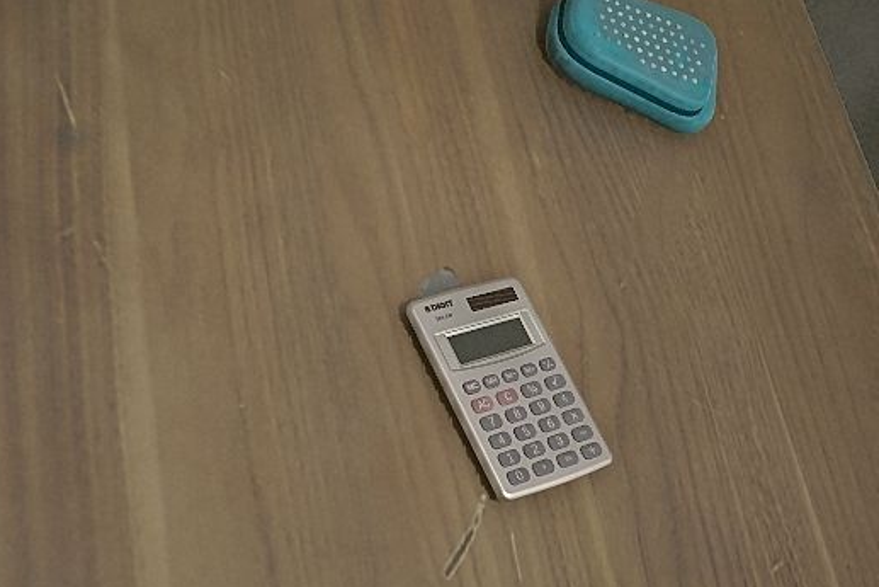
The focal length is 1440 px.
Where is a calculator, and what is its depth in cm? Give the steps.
Pixel: (495, 319)
Edges: (461, 287), (559, 485)
Size in the image = sqrt((559 - 461)^2 + (485 - 287)^2) = 221 px
True size: about 8.8 cm
Depth = focal length * true size / size in the image = 1440 * 8.8 / 221 = 57.3 cm
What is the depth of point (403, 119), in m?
0.623
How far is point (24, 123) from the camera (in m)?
0.548
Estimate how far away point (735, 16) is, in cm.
75.1
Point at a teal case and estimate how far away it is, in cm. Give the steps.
Pixel: (653, 60)
Edges: (550, 11), (715, 90)
Size in the image = sqrt((715 - 550)^2 + (90 - 11)^2) = 183 px
True size: about 8.6 cm
Depth = focal length * true size / size in the image = 1440 * 8.6 / 183 = 67.7 cm
